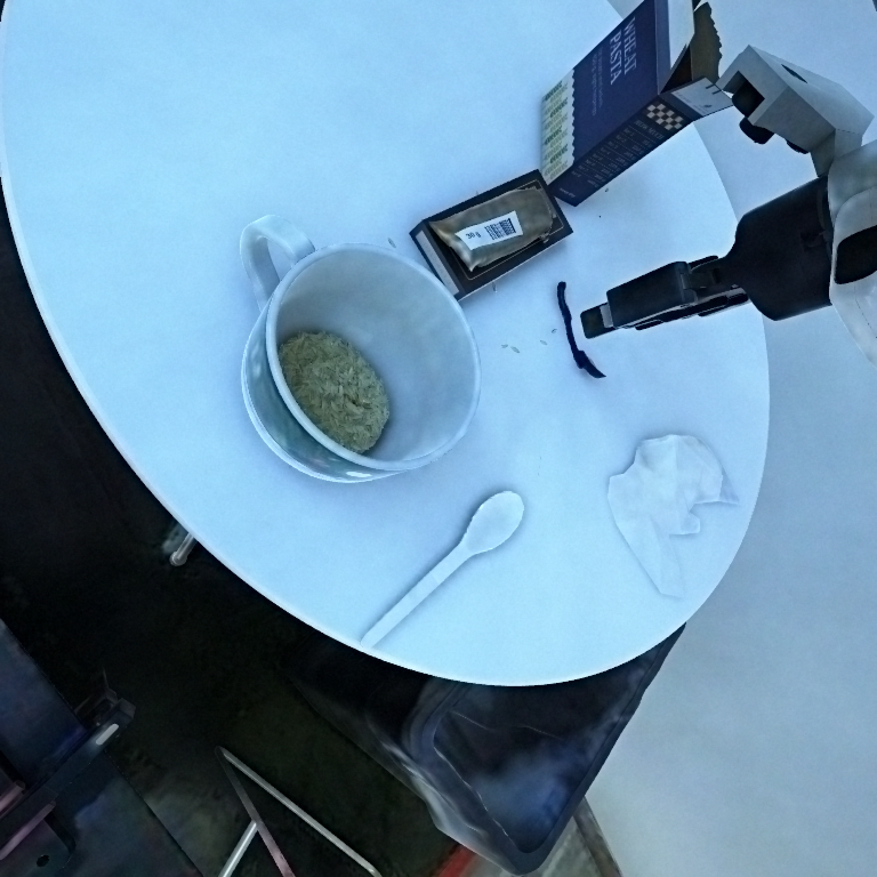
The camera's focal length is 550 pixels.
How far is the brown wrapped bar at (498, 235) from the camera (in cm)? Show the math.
Real span ≈ 4.2 cm
Endpoints: (486, 202), (506, 255)
Span in pixels = √((506 − 486)² + (255 − 202)²) = 57 px
Distance from the camera = focal length × real span / span in pixels = 550 × 4.2 / 57 = 40.5 cm
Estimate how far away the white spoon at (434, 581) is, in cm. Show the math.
Real span ≈ 15.1 cm
Endpoints: (367, 649), (520, 496)
Span in pixels = √((520 − 367)² + (649 − 496)²) = 216 px
Distance from the camera = focal length × real span / span in pixels = 550 × 15.1 / 216 = 38.4 cm
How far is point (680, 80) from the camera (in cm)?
45.5
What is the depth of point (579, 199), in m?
0.524
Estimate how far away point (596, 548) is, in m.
0.456
